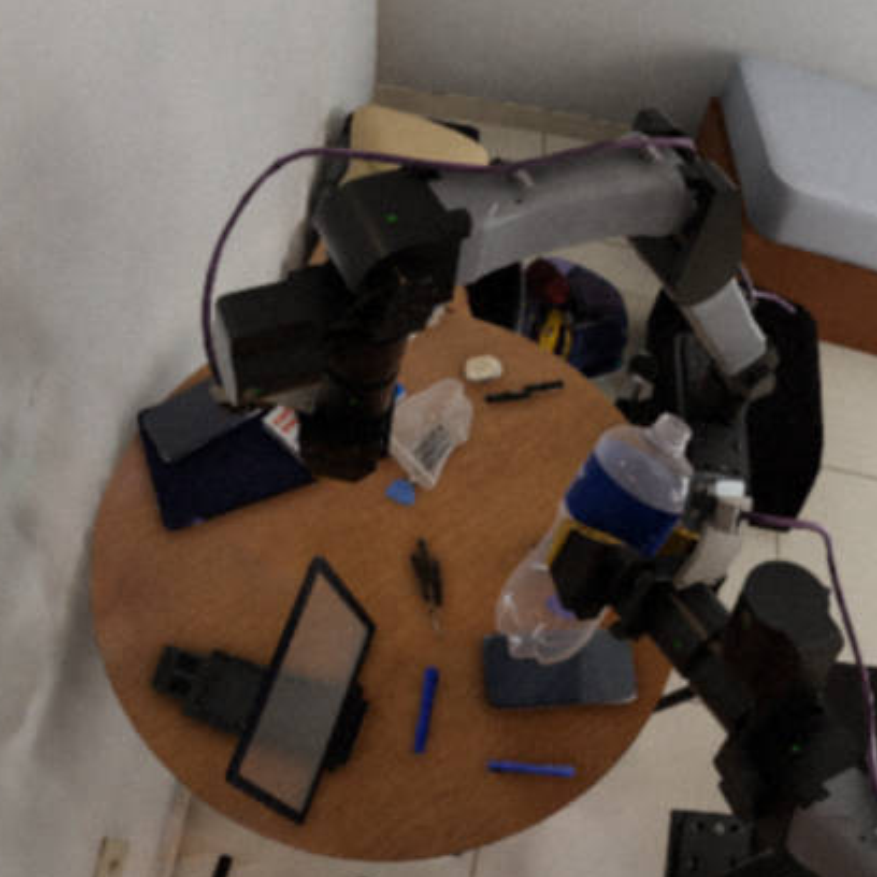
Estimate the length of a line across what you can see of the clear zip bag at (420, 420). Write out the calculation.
Physical size ≈ 7.0 cm
Opposite edges: (400, 406), (455, 444)
Apparent size = √((455 - 400)² + (444 - 406)²) = 67 px
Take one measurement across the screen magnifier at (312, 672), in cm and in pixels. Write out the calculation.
Physical size ≈ 16.0 cm
Opposite edges: (234, 734), (375, 623)
Apparent size = √((375 - 234)² + (734 - 623)²) = 179 px
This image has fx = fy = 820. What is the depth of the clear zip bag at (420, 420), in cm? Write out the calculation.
Distance from the camera = focal length · physical size / apparent size = 820 · 7.0 / 67 = 85.7 cm
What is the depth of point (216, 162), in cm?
99.9
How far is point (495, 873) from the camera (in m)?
1.331
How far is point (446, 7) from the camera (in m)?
2.031
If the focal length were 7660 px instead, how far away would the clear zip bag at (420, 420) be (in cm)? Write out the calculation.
Distance from the camera = focal length · physical size / apparent size = 7660 · 7.0 / 67 = 800.3 cm
